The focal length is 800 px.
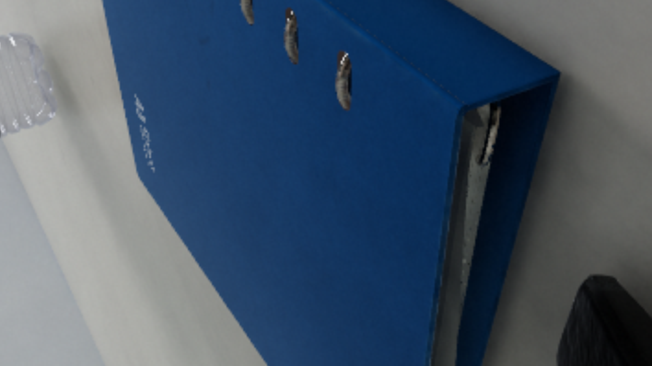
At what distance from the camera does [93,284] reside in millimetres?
623

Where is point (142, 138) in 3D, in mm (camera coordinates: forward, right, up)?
(307, -71, 17)

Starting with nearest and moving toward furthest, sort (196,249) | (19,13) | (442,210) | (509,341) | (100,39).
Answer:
(442,210)
(509,341)
(196,249)
(100,39)
(19,13)

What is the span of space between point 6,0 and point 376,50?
1.665ft

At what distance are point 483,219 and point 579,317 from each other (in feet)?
0.12

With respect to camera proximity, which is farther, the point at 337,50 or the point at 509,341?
the point at 509,341

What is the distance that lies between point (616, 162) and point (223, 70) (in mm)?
106

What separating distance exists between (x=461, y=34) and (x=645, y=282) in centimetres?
5.0

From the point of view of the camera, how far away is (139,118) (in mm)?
301

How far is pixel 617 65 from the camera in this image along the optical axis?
122mm

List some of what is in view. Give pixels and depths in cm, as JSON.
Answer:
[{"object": "blue binder", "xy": [395, 118], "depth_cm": 13.9}]

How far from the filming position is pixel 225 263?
0.882 feet

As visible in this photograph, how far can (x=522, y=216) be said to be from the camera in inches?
5.94

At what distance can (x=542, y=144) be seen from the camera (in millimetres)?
142

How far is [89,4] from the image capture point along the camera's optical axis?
37.2cm

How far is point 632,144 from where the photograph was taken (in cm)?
12.5

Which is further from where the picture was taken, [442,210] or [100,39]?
[100,39]

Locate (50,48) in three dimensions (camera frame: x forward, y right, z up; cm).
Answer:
(48.3, -17.0, 8.3)
